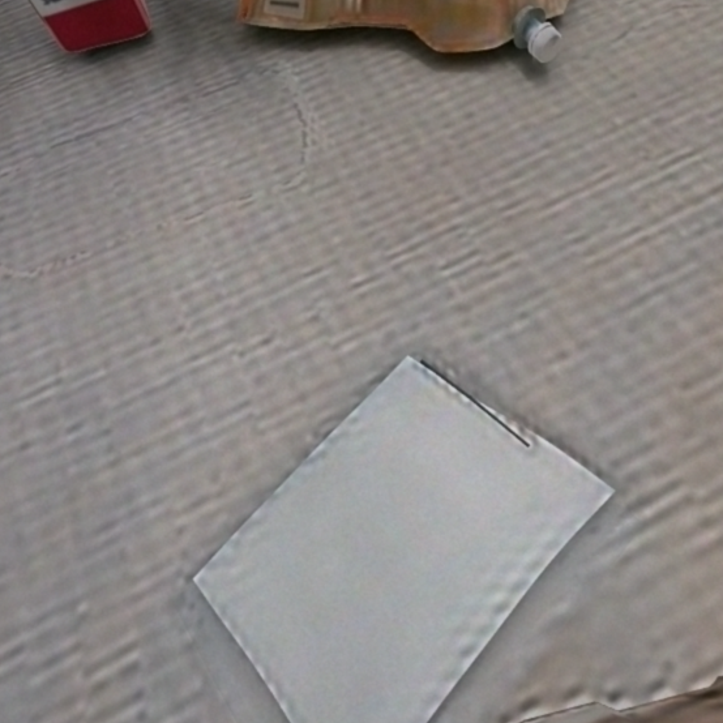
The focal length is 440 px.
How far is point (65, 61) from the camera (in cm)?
27.4
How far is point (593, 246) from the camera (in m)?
0.200
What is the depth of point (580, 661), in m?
0.147
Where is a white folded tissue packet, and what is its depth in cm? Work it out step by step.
Location: (341, 644)
Edge pixels: (262, 504), (507, 699)
Apparent size = √((507 − 262)² + (699 − 504)²) = 313 px
Real size ≈ 10.8 cm
Depth = focal length × real size ÷ apparent size = 440 × 10.8 ÷ 313 = 15.2 cm
